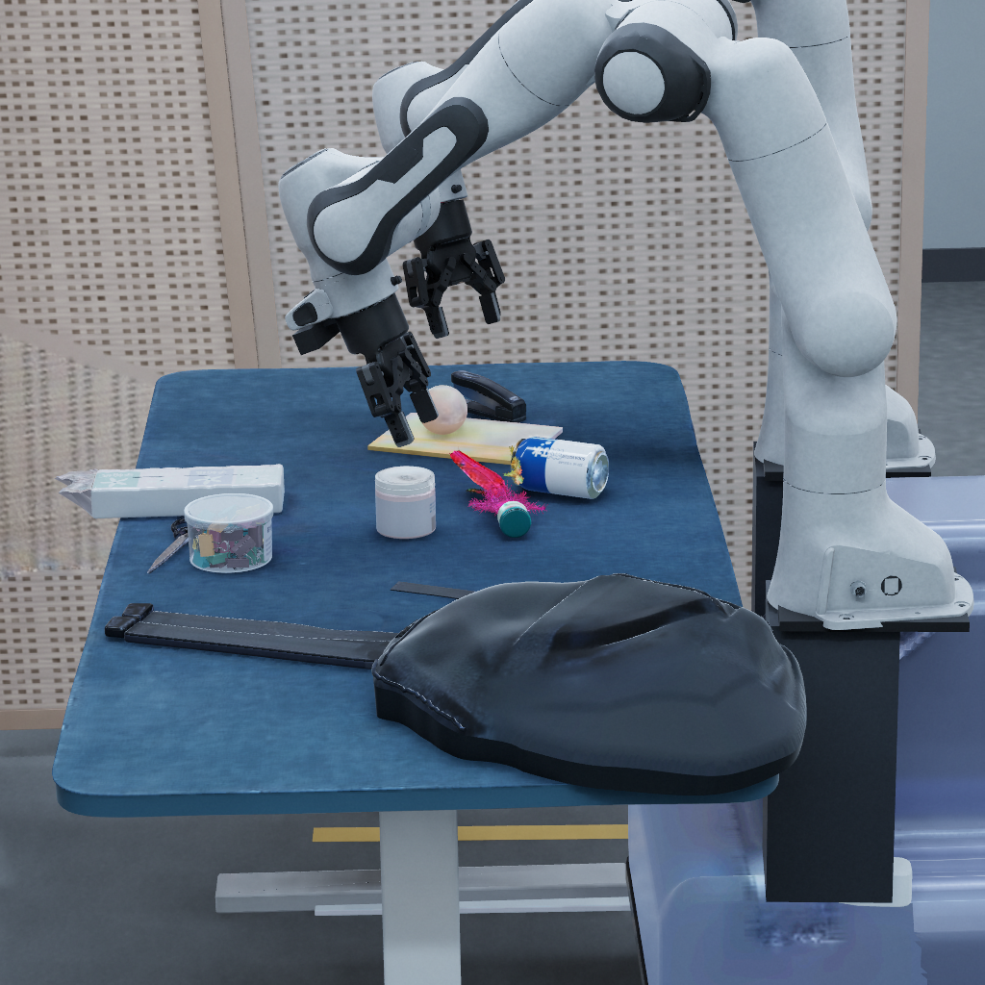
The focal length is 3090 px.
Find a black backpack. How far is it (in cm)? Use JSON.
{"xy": [710, 664], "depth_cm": 304.3}
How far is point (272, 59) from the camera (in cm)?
443.0
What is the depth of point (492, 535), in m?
3.613
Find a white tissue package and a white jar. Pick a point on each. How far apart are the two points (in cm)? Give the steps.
White tissue package: at (140, 494), depth: about 368.0 cm
White jar: at (413, 524), depth: about 359.7 cm
Difference across the image: about 32.9 cm
Depth difference = 368.0 - 359.7 = 8.3 cm
Distance = sqrt(difference across the image^2 + depth difference^2) = sqrt(32.9^2 + 8.3^2) = 33.9 cm
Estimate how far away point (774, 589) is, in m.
3.372
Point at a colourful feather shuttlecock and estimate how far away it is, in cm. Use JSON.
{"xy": [514, 518], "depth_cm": 359.0}
